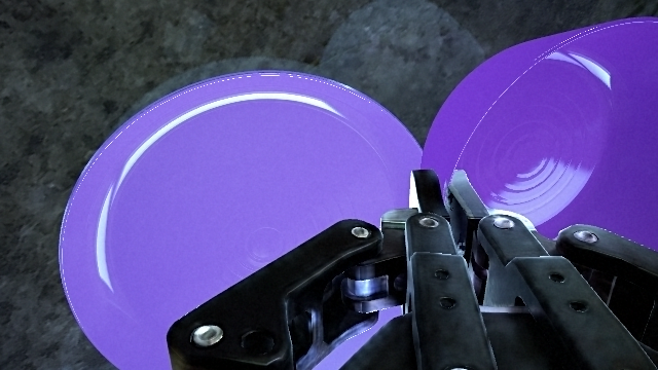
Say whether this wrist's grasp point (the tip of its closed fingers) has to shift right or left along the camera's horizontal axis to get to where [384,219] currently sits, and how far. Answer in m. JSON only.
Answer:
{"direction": "left", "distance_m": 0.022}

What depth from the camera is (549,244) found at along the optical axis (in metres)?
0.12

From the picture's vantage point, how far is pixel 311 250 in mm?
113

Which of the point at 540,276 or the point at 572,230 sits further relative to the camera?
the point at 572,230

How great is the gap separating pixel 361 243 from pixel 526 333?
0.137 ft

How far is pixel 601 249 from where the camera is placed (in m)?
0.11

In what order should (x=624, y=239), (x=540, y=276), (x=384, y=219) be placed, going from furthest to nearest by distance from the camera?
(x=384, y=219) > (x=624, y=239) > (x=540, y=276)

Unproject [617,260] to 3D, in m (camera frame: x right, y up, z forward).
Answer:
(0.066, -0.017, 0.108)

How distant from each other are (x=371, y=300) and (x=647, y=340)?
6.3 cm

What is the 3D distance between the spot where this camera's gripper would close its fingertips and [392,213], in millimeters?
35

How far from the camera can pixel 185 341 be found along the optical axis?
0.09 metres

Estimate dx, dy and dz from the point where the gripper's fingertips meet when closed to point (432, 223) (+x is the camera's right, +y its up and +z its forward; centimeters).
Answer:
(-1.1, -0.6, -4.7)

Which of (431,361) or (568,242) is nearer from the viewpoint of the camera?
(431,361)

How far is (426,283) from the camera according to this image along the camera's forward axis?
9.2cm

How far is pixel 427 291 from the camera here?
9.0cm

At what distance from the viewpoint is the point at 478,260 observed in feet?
0.41

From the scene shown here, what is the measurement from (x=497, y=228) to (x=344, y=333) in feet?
0.15

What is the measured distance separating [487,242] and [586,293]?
0.098 feet

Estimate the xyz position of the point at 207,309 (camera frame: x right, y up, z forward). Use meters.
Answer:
(-0.024, -0.024, 0.093)

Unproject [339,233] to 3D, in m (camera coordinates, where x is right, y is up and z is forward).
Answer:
(0.003, -0.012, 0.119)

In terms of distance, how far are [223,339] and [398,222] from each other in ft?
0.21

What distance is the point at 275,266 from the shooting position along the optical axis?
10.6 cm

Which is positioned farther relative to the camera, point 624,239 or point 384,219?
point 384,219

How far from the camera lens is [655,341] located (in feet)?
0.35

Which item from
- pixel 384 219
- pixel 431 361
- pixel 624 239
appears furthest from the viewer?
pixel 384 219
